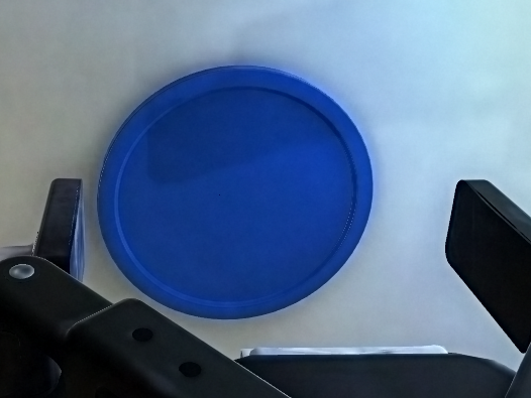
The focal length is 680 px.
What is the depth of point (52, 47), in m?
0.170
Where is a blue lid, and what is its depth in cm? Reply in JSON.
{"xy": [290, 187], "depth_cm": 18.5}
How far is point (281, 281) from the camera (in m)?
0.196
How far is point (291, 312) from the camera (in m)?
0.203
